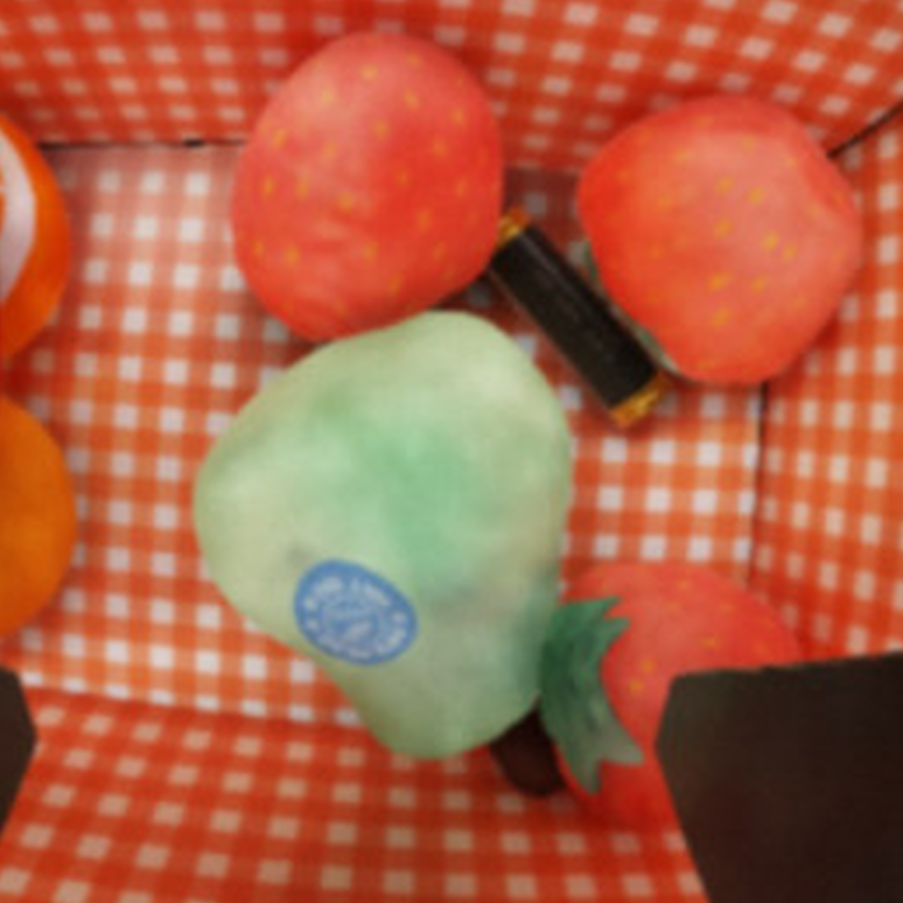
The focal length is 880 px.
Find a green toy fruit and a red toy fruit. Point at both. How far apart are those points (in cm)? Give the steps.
Green toy fruit: at (330, 498), depth ≈ 12.8 cm
Red toy fruit: at (383, 180), depth ≈ 13.5 cm
Offset across the image ≈ 5.0 cm
Depth offset = 13.5 - 12.8 = 0.7 cm
Total distance = √(offset across the image² + depth offset²) = √(5.0² + 0.7²) = 5.0 cm
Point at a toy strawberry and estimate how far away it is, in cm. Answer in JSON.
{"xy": [750, 264], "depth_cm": 13.9}
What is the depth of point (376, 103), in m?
0.132
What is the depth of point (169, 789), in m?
0.159
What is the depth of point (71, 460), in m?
0.188
